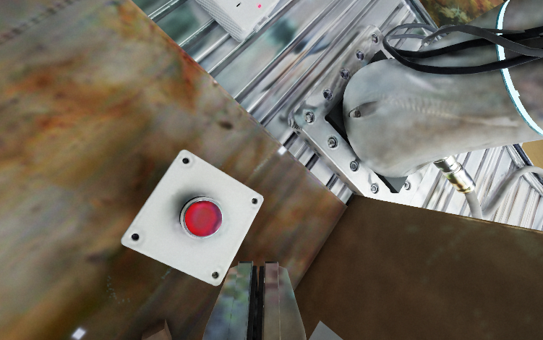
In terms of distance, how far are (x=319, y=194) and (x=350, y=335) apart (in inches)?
5.94

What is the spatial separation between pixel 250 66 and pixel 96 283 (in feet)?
0.899

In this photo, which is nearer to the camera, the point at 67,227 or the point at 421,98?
the point at 67,227

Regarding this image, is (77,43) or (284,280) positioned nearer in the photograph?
(284,280)

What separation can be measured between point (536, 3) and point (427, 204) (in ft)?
0.956

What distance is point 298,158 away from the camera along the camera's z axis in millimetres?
306

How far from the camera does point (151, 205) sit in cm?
15.8

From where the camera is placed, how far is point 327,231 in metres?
0.309

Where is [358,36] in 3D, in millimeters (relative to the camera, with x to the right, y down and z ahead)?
(128, -194, 349)

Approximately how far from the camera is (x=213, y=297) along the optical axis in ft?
0.808

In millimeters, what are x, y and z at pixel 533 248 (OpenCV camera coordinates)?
(201, 60, 185)

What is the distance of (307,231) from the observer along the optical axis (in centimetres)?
29.8

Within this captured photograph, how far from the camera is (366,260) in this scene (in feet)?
0.839

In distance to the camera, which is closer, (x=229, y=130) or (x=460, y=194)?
(x=229, y=130)

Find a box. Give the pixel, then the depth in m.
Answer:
[182, 208], 0.161 m

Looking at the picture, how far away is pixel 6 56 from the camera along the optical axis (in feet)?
0.665

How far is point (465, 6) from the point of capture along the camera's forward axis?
0.880 metres

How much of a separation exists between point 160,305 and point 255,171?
0.163 m
